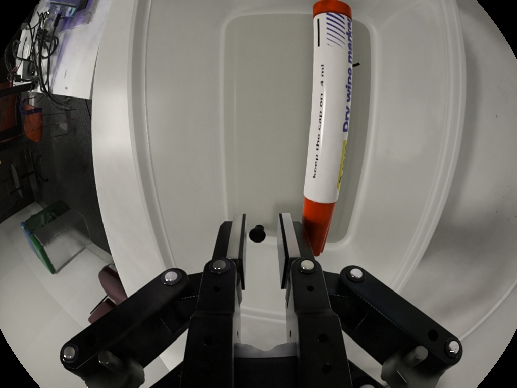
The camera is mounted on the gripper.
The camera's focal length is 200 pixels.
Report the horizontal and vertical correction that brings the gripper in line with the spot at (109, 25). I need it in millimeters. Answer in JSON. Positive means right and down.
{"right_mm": -123, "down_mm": -151}

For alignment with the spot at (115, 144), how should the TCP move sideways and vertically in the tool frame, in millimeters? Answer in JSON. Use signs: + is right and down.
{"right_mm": -116, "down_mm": -46}

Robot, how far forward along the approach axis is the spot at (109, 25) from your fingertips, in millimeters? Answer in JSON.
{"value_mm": 45}

